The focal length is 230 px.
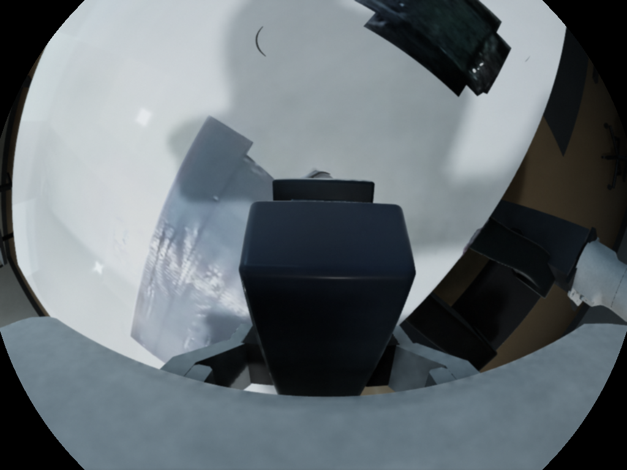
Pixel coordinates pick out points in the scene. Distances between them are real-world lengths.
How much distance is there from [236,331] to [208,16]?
0.250 meters

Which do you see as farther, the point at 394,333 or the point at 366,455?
the point at 394,333

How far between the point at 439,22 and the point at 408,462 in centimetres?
26.7

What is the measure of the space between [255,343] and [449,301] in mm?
1294

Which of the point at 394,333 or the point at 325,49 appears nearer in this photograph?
the point at 394,333

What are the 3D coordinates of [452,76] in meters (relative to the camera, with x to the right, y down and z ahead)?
(0.120, -0.137, 0.135)

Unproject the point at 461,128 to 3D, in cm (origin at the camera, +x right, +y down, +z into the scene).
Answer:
(12.6, -9.1, 14.9)

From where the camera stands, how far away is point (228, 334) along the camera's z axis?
0.710ft

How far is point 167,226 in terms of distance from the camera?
0.182m

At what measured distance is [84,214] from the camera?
0.180 meters

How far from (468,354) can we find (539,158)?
1233 millimetres

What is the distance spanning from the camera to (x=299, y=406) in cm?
3.0

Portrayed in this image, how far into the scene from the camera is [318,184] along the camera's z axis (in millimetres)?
85

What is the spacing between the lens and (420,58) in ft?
0.435

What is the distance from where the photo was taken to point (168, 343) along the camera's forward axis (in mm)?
229

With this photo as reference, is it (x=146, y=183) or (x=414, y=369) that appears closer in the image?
(x=414, y=369)

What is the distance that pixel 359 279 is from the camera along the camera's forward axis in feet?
0.123
